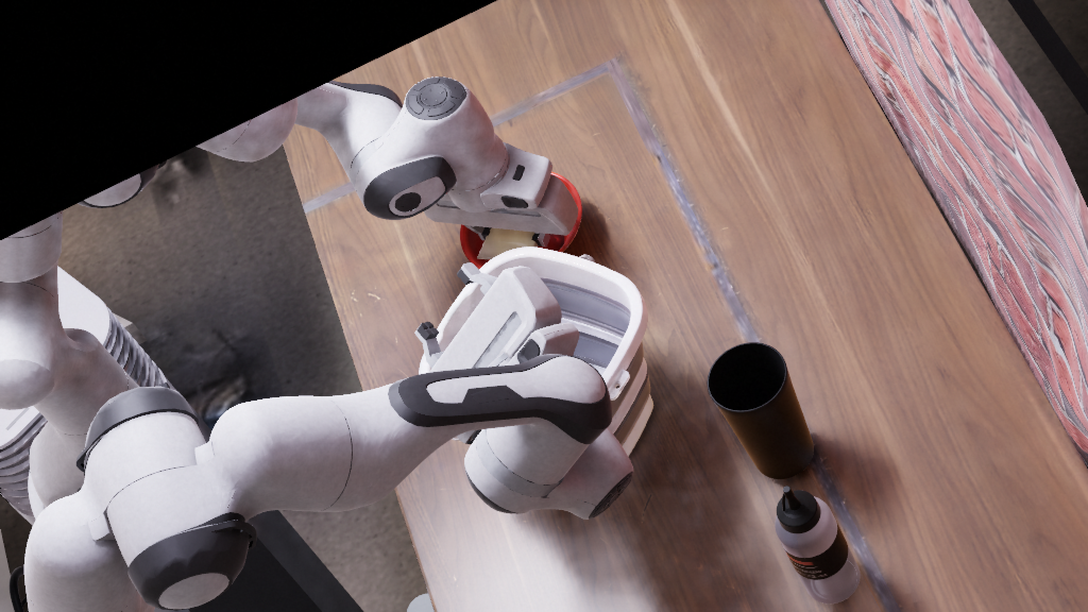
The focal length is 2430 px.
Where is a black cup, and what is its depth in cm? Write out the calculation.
Location: (779, 443)
Edges: (728, 423), (797, 399)
Apparent size = √((797 − 728)² + (423 − 399)²) = 73 px
True size ≈ 8.2 cm
Distance from the camera = focal length × true size ÷ apparent size = 2430 × 8.2 ÷ 73 = 273.0 cm
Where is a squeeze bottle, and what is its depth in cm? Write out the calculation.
Location: (829, 566)
Edges: (793, 566), (845, 540)
Apparent size = √((845 − 793)² + (566 − 540)²) = 58 px
True size ≈ 6.2 cm
Distance from the camera = focal length × true size ÷ apparent size = 2430 × 6.2 ÷ 58 = 259.8 cm
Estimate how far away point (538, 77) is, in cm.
325.0
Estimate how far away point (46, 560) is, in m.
2.273
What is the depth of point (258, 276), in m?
4.409
